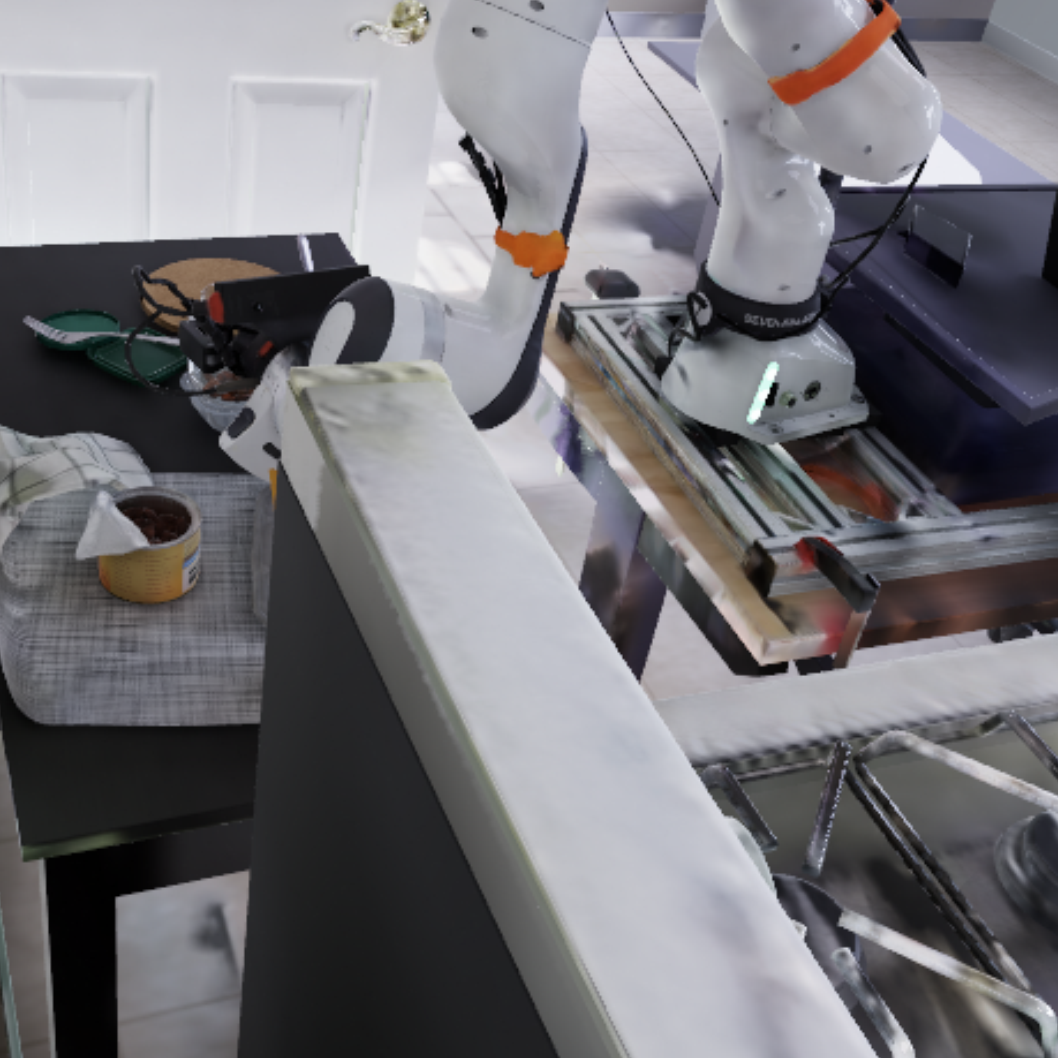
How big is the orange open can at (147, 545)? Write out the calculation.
Actual size ≈ 9.8 cm
Opposite edges: (78, 545), (199, 545)
Apparent size = 199 − 78 = 121 px
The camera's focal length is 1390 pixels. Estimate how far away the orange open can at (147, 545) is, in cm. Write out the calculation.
Depth = focal length × actual size ÷ apparent size = 1390 × 9.8 ÷ 121 = 112.6 cm
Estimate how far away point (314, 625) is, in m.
0.62
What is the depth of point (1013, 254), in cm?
167.7
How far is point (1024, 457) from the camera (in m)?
1.46
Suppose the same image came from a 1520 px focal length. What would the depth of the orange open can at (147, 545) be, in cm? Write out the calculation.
Depth = focal length × actual size ÷ apparent size = 1520 × 9.8 ÷ 121 = 123.1 cm
